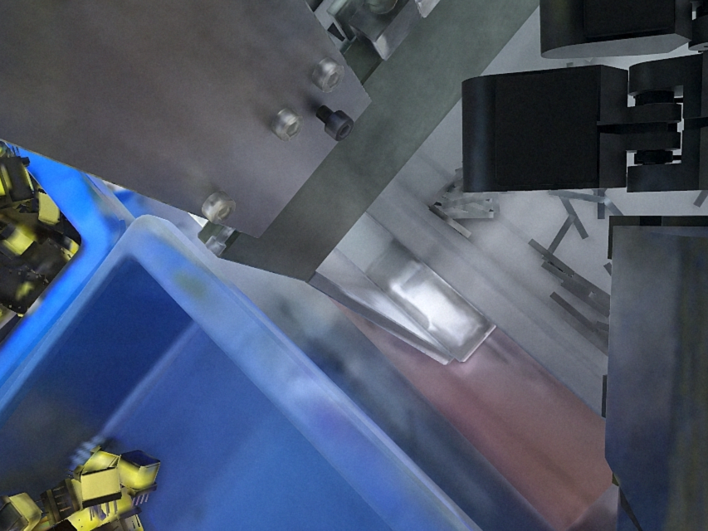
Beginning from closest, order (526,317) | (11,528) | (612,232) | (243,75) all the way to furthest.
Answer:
(612,232), (243,75), (526,317), (11,528)

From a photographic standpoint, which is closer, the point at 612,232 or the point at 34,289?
the point at 612,232

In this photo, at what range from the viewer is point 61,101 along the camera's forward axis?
8.6 cm

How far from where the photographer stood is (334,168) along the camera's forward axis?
0.164m

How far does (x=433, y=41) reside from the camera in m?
0.157

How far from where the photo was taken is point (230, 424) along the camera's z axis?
313mm

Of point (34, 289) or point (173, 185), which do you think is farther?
point (34, 289)

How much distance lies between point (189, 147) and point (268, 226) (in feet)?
0.155

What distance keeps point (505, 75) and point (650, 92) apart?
0.028m

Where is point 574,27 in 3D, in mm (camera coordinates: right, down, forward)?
(43, -47, 118)

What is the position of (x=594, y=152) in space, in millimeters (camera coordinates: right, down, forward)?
(44, -21, 110)

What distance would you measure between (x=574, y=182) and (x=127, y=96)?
8.0cm

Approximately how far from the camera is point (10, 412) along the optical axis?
0.837 ft

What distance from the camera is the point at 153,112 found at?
0.100 m

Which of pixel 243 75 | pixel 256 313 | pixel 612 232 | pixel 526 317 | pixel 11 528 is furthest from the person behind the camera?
pixel 11 528

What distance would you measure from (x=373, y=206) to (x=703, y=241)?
25.0 centimetres

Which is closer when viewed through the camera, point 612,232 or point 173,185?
point 612,232

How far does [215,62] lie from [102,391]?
236 mm

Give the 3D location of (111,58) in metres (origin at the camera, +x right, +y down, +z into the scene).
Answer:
(-0.035, -0.030, 0.087)

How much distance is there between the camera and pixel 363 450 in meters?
0.205

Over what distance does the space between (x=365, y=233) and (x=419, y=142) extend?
0.103 m

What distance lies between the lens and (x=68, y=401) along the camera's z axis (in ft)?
0.916

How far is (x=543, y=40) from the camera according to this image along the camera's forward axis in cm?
12.4
